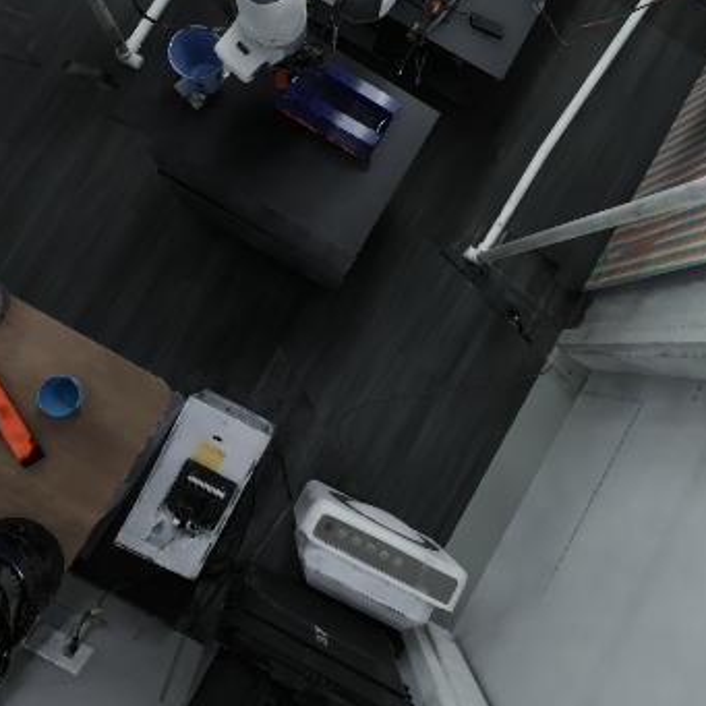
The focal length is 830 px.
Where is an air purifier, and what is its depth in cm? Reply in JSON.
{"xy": [406, 589], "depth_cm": 196.1}
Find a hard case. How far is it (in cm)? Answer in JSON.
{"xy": [321, 688], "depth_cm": 177.2}
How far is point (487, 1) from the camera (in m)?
1.666
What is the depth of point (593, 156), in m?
2.607
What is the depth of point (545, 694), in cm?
170.4
